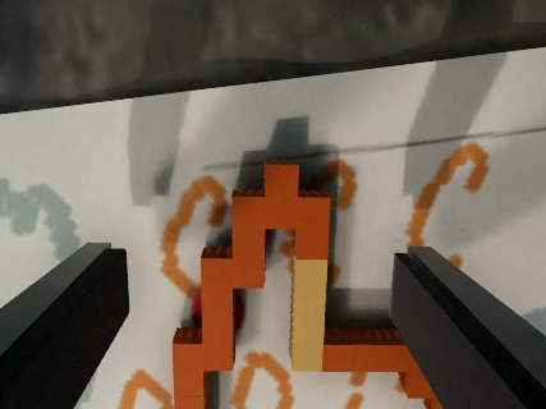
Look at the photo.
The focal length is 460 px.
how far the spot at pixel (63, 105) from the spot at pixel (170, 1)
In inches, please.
1.1
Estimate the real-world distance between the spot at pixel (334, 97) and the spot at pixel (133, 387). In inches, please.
3.0
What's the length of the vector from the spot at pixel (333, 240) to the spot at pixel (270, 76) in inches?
1.4
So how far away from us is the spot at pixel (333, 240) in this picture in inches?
3.8
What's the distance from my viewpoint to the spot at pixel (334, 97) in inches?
3.5
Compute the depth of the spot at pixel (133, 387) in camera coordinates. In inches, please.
4.1
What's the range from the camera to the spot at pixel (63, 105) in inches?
3.5
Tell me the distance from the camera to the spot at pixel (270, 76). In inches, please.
3.5
